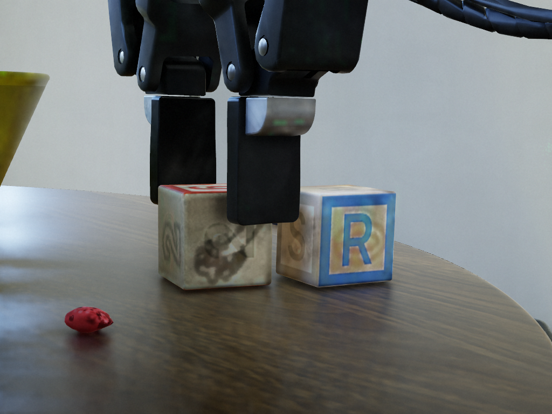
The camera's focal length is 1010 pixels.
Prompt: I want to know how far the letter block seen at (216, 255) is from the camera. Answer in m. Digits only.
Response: 0.31

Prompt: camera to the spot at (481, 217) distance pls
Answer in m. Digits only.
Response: 1.74

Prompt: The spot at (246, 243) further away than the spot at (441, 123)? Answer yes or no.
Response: no

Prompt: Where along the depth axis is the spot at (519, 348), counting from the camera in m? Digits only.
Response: 0.25

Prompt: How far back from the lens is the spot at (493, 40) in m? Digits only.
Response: 1.70

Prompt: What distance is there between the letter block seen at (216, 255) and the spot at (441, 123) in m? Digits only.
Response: 1.46

